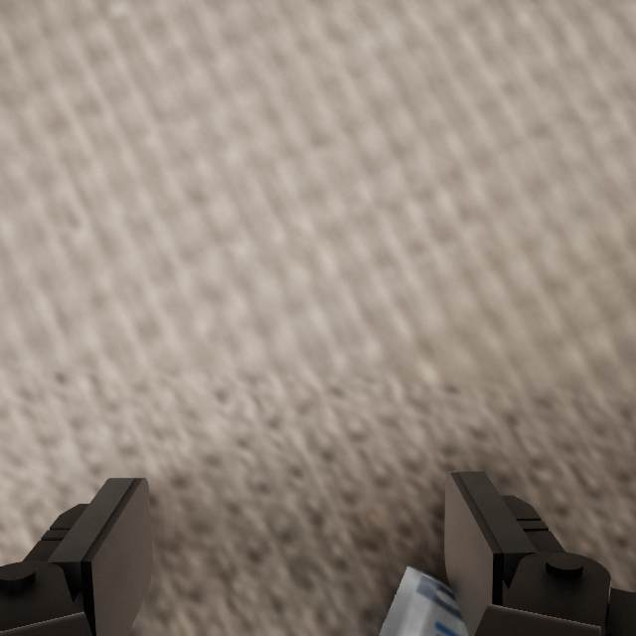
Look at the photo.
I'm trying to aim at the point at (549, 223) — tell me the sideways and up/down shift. Approximately 5.7 cm to the right and 5.7 cm up.
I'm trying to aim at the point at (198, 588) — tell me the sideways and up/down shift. Approximately 2.1 cm to the left and 1.9 cm down.
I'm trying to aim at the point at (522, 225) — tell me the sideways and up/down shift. Approximately 5.1 cm to the right and 5.6 cm up.
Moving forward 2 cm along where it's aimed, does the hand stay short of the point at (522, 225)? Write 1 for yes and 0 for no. 1
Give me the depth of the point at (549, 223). Approximately 17.6 cm.
